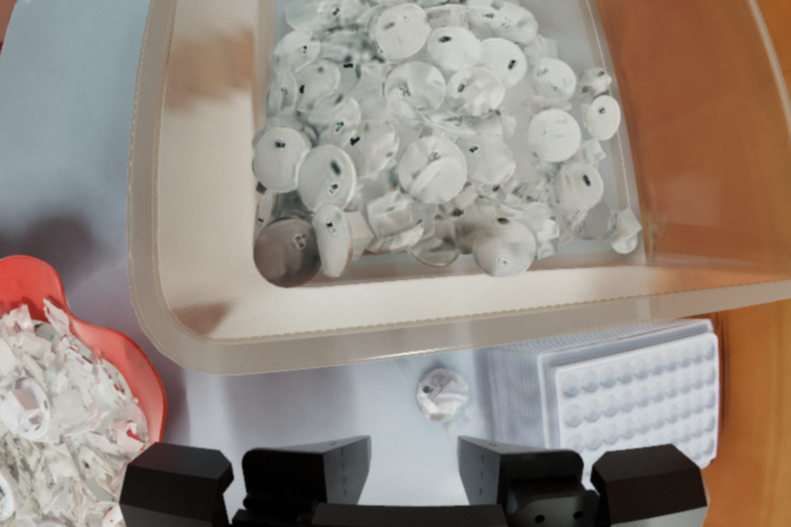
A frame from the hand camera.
Ignoring sideways offset, the loose white housing at column 448, row 383 is ahead of the fingertips along the tool axis by 1.8 in.
When pixel column 522, row 200 and the whitish round disc at column 416, row 84 are compared by distance to the fingertips, the closer is pixel column 522, row 200.
In this camera frame, the fingers aim at the loose white housing at column 448, row 383 once they move up.
To line up with the loose white housing at column 448, row 383, the gripper must shift right.
I can touch pixel column 301, row 201 with my fingertips by moving 2.1 in to the left, 4.5 in up and 0.5 in forward.
